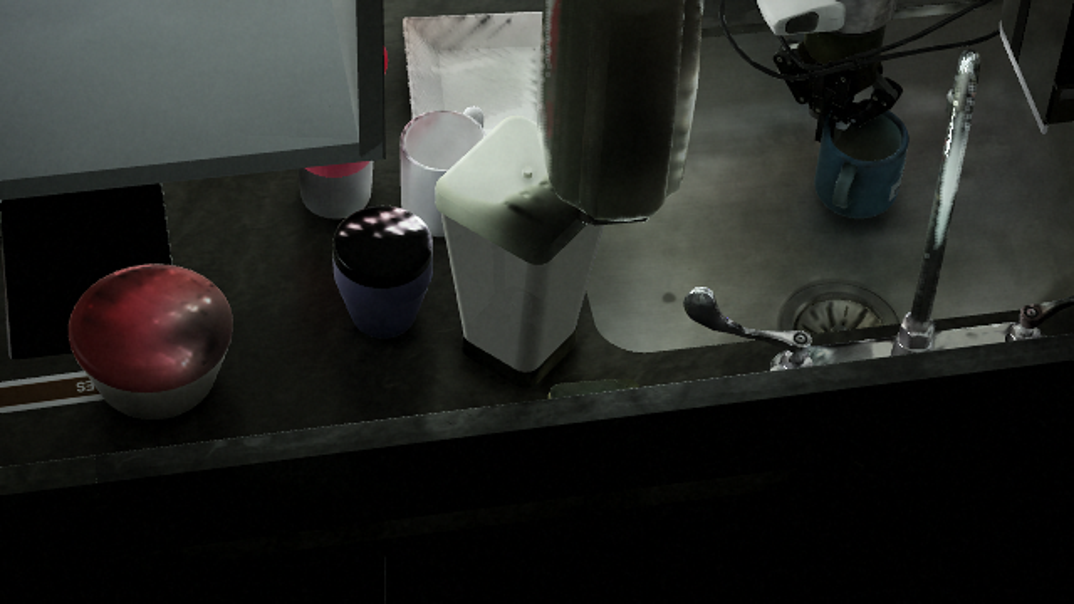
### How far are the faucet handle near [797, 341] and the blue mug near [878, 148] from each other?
0.5 m

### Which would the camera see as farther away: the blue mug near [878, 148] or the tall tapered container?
the blue mug

